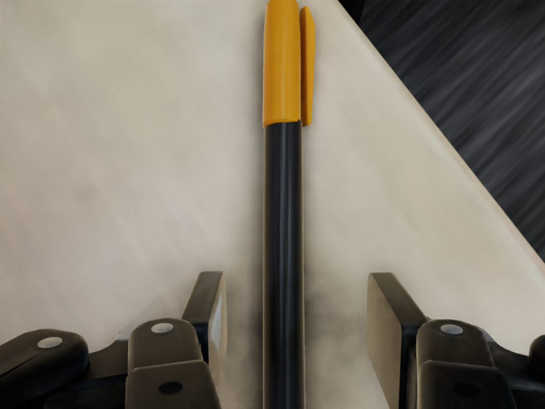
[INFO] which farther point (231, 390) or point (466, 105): point (466, 105)
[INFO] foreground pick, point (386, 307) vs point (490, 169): point (386, 307)
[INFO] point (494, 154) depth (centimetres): 118
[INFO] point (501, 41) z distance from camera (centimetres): 124
